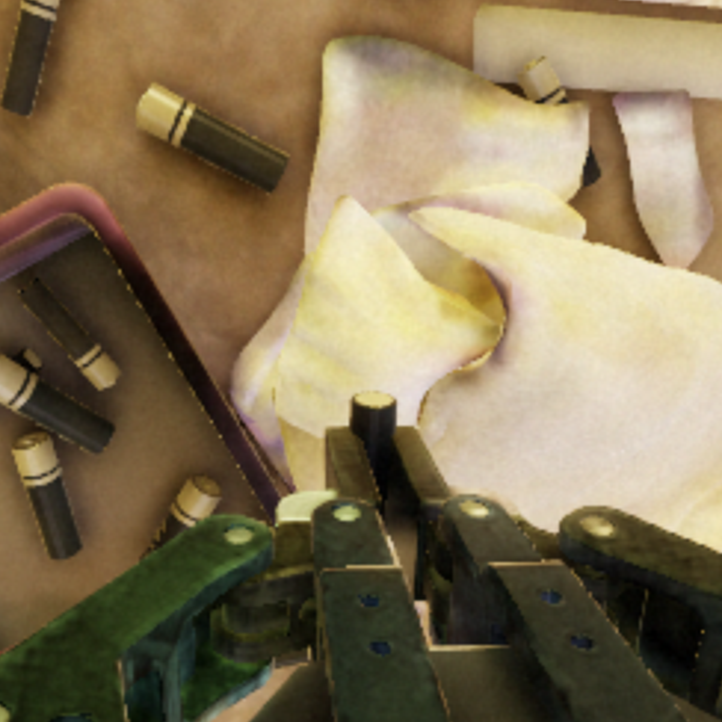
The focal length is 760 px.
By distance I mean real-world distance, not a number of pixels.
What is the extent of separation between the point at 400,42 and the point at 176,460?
16.5 centimetres

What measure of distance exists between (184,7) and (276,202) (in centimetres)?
6.7

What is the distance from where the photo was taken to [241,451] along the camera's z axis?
0.779ft

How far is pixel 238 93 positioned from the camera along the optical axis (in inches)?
9.76

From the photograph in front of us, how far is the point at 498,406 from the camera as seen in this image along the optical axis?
216mm

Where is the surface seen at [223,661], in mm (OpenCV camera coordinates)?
(-23, 50, 121)

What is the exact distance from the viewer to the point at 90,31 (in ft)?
0.771

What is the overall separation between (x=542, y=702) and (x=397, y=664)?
0.017m

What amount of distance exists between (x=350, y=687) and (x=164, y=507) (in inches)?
8.82

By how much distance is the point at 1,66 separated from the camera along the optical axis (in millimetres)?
235

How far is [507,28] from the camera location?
250 mm

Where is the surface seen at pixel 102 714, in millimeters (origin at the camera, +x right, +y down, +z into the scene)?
(-29, 39, 80)

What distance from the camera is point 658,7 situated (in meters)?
0.257

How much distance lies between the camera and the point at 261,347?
0.270 meters

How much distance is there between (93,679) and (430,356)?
13.9cm

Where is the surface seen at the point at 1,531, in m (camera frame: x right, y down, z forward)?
(-0.144, 0.068, 0.285)

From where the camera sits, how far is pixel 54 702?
0.264 feet

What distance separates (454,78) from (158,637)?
0.656 feet
